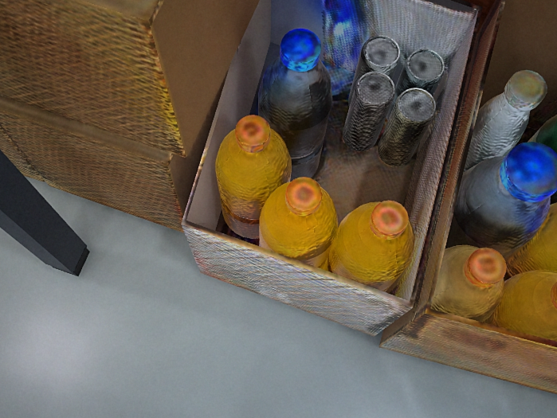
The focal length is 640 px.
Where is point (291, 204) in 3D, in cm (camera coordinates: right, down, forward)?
(1.3, -0.5, 63.9)

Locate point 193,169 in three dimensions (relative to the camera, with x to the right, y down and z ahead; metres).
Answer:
(-0.106, -0.049, 0.794)

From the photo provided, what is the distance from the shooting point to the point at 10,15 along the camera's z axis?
51.4 centimetres

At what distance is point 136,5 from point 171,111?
134 millimetres

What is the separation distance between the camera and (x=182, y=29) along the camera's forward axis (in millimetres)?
525

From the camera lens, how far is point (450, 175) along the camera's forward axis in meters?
0.697

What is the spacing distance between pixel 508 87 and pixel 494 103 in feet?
0.144

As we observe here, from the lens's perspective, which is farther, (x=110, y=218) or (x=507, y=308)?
(x=110, y=218)

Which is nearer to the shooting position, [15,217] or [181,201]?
[15,217]

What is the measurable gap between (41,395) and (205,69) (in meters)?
0.483

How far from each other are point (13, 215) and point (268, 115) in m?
0.295

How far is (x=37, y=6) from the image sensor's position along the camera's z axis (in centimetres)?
48.7

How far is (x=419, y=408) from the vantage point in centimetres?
82.8

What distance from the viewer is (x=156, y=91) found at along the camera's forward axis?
552 millimetres

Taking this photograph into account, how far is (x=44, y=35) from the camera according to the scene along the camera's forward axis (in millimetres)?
526

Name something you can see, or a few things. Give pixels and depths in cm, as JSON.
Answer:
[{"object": "grey can", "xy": [407, 135], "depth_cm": 83.8}]

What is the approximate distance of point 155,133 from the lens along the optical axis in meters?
0.639
